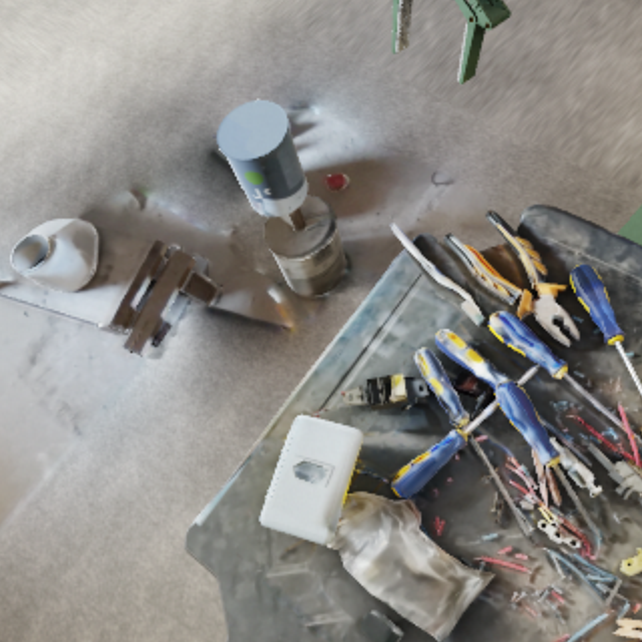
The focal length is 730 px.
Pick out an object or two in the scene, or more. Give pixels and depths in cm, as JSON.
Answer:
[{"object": "screwdriver", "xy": [470, 354], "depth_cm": 79.4}, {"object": "grey cylinders", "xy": [303, 223], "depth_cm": 157.1}]

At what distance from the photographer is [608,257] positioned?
2.743ft

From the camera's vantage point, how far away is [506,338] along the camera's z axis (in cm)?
80.2

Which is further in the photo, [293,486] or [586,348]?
[586,348]

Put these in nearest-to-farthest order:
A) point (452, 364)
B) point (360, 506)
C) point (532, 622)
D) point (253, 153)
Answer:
point (532, 622) < point (360, 506) < point (452, 364) < point (253, 153)

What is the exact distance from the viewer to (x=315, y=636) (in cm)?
72.5

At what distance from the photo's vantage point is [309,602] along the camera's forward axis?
740 mm

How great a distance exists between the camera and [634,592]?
68.3 centimetres

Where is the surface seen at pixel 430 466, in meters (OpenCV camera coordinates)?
(0.111, 0.150, 0.752)

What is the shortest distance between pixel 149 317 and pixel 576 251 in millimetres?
1130

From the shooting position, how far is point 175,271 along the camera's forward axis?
1774 millimetres

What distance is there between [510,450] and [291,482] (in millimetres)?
229

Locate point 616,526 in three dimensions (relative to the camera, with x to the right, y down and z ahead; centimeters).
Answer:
(28.2, 19.8, 71.1)

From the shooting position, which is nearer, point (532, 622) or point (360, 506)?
point (532, 622)

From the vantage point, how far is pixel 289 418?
2.740ft

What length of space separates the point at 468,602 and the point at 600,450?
0.203m

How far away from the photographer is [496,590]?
709 mm

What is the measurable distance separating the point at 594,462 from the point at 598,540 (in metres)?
0.077
